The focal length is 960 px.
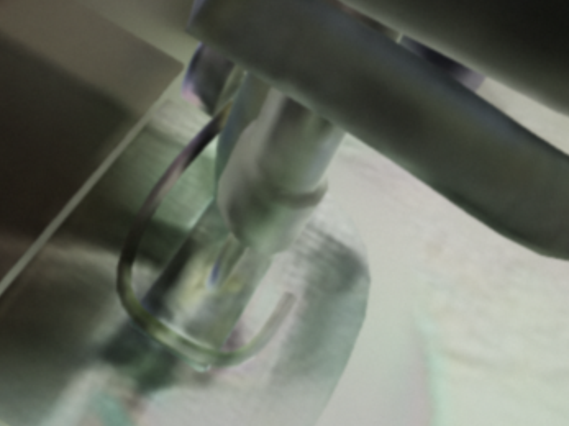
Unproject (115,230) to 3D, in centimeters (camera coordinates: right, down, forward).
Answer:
(-2.5, 0.3, 14.1)

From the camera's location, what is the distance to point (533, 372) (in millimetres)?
153

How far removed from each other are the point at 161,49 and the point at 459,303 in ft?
0.22

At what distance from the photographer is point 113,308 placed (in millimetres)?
133

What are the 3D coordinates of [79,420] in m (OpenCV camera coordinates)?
(-0.026, 0.027, 0.122)

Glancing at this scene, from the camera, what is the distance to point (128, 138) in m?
0.15

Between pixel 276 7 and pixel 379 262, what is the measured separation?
94 mm

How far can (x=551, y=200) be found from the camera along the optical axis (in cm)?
6.7

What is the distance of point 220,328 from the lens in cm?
13.1

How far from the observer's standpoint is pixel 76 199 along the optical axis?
0.14 meters

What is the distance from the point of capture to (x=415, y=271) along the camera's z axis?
0.516 ft

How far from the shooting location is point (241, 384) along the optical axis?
13.3cm

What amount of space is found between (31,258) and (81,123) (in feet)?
0.09

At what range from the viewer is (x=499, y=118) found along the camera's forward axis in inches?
2.63

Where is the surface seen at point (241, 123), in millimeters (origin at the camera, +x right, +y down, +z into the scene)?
(-6, -12, 125)
